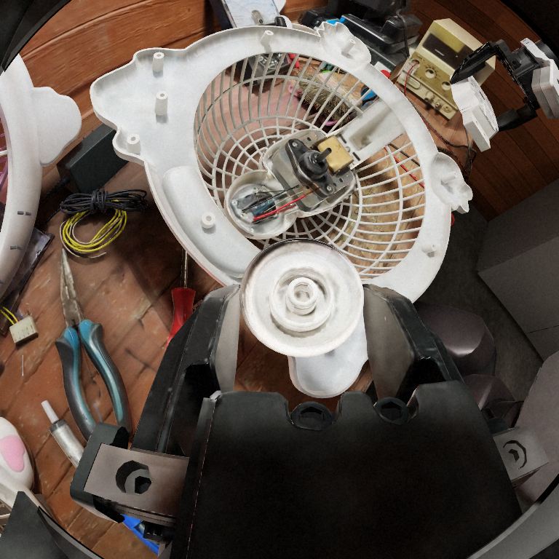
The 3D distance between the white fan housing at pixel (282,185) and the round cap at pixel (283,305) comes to 17.7 cm.
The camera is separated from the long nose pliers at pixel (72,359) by 18.5 cm.
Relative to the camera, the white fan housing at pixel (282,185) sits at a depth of 26.0 cm.
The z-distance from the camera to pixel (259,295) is 11.2 cm.
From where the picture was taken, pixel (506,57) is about 17.3 cm away.
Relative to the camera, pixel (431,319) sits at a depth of 36.3 cm.
